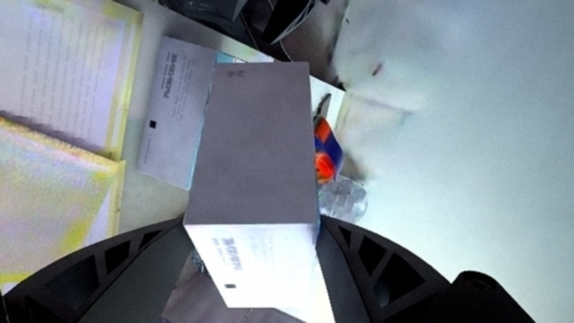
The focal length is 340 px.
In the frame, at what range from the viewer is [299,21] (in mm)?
309

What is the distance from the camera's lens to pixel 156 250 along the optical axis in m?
0.10

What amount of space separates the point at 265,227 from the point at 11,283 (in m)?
0.16

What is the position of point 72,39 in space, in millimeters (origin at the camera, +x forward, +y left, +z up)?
(171, 108, 62)

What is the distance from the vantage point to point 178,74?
0.781 feet

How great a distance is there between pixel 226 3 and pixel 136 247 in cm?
17.5

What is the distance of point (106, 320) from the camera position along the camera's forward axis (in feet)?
0.24

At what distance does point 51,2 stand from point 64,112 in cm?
5.4

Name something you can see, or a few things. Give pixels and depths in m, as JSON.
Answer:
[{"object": "yellow-bordered card", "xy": [134, 37], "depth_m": 0.211}]

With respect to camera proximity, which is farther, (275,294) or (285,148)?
(275,294)

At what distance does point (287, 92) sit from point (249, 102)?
18 mm

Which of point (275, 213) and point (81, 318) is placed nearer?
point (81, 318)

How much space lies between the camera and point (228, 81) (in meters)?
0.16

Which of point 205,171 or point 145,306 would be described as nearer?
point 145,306

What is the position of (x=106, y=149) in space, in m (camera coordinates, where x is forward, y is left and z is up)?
(0.218, 0.116, 0.008)

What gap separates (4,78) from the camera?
0.488ft

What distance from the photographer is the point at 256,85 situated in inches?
6.12

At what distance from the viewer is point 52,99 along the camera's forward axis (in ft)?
0.57
